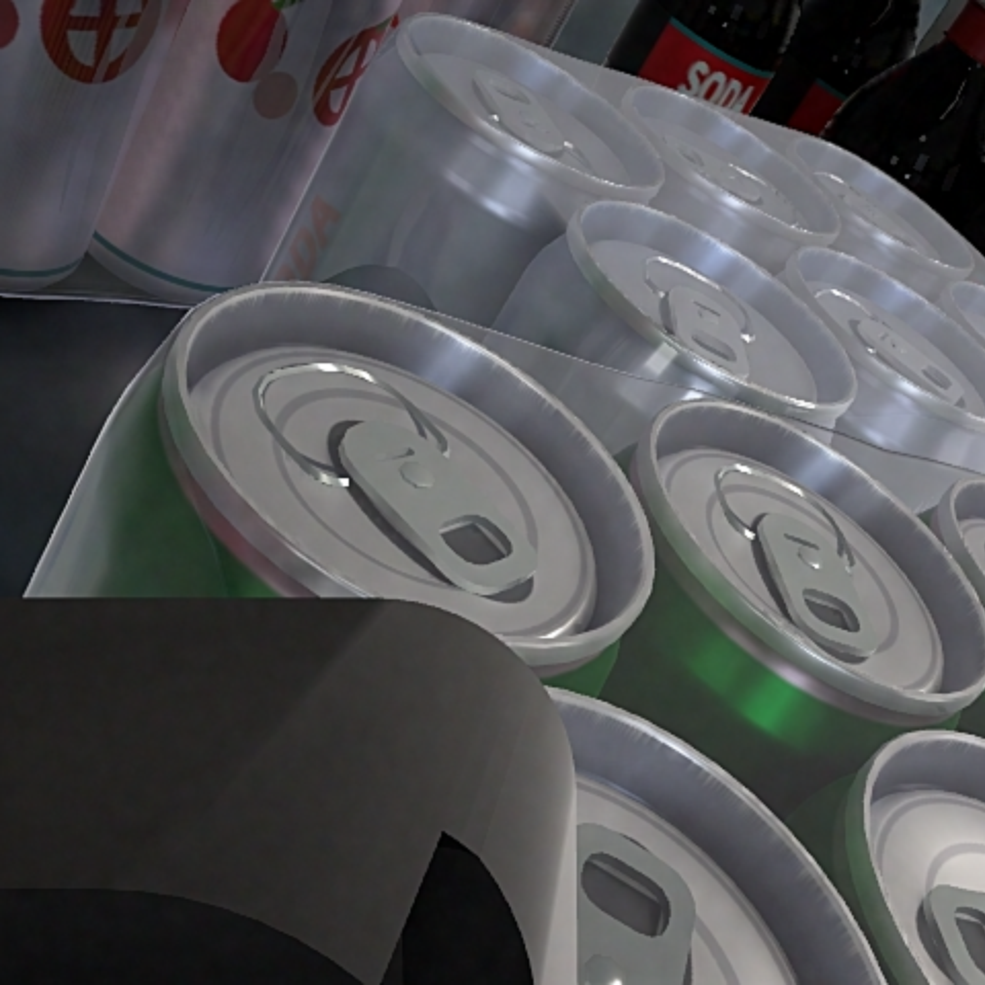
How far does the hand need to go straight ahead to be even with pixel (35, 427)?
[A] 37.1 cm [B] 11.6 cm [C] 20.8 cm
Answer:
[C] 20.8 cm
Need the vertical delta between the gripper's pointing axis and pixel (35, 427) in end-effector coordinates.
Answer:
1.5 cm up
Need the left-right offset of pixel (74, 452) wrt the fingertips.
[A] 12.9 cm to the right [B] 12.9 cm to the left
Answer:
[B] 12.9 cm to the left
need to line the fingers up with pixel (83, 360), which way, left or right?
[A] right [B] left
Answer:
[B] left
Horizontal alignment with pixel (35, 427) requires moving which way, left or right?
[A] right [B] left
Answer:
[B] left
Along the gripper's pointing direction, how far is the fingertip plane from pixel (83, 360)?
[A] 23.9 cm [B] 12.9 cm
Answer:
[A] 23.9 cm
